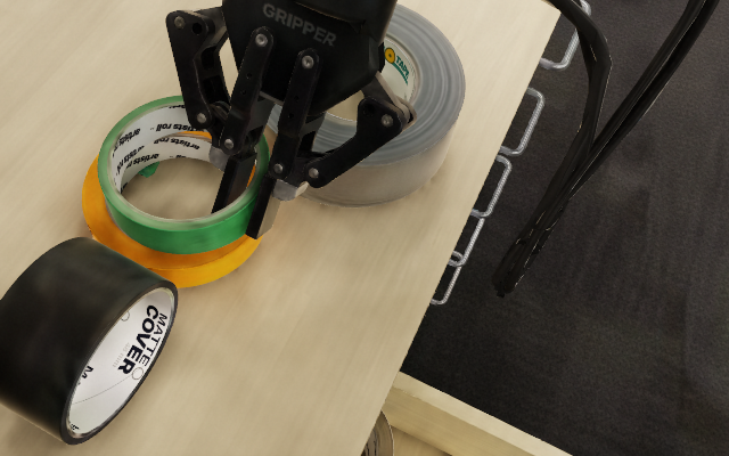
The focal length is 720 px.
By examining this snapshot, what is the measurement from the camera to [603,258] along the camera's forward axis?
4.932 feet

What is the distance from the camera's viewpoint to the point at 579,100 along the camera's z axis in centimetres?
171.4

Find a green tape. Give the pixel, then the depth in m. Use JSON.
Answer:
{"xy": [171, 110], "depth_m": 0.409}

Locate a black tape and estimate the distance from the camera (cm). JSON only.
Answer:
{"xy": [89, 312], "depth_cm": 31.4}

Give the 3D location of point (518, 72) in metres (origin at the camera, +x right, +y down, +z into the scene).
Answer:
(0.115, -0.116, 0.535)

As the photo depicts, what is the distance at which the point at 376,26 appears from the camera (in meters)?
0.33

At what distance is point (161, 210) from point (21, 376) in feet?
0.50

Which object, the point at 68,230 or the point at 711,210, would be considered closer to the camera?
the point at 68,230

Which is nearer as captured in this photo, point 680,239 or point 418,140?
point 418,140

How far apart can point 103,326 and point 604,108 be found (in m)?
1.59

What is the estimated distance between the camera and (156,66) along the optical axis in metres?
0.50

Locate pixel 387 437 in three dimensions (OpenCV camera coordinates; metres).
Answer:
(0.016, 0.144, 0.496)

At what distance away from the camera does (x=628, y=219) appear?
155.9 centimetres

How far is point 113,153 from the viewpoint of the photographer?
15.22 inches

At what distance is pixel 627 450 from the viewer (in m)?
1.30

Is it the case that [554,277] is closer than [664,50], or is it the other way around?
[664,50]

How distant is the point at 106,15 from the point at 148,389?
28.0 centimetres

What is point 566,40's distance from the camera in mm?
1810

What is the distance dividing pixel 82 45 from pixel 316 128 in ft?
0.75
